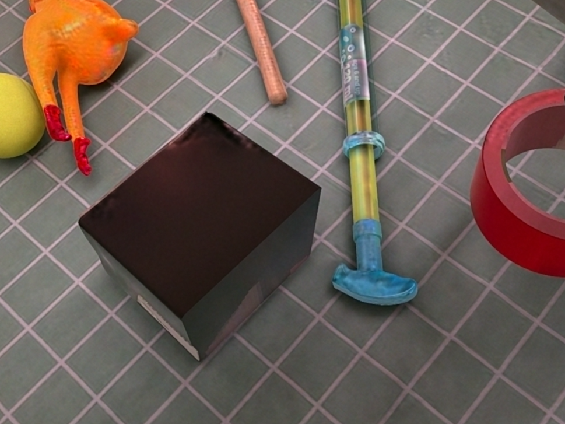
Comparing the black box at (238, 207) and the orange rubber chicken at (97, 48), the more distant object is the orange rubber chicken.
Comparing the red tape roll at (556, 245) and the point at (13, 328), the smaller distance from the camera belongs to the red tape roll at (556, 245).
Measured point to point, the red tape roll at (556, 245) and the point at (247, 243) are 0.17 metres apart.
